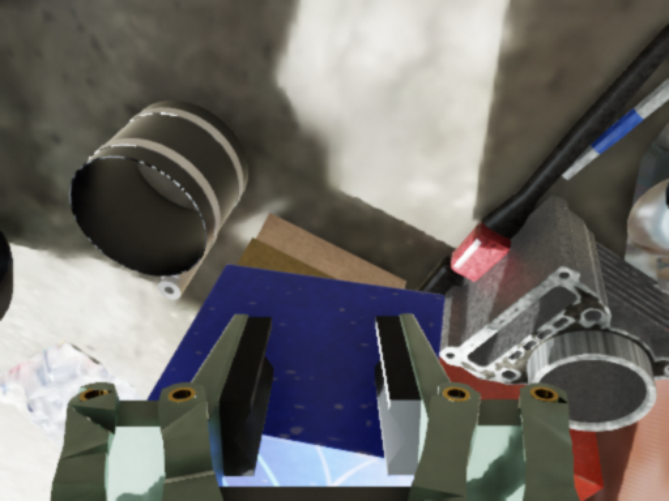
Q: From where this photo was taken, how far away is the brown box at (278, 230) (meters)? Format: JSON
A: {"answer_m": 0.428}
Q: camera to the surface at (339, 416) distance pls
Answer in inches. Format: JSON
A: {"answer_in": 6.9}
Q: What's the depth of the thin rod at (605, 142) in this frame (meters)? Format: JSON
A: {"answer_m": 0.339}
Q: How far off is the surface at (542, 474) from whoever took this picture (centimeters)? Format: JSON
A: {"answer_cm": 10.6}
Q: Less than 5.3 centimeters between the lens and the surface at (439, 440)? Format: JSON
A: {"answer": false}
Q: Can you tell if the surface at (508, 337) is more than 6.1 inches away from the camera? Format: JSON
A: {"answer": true}
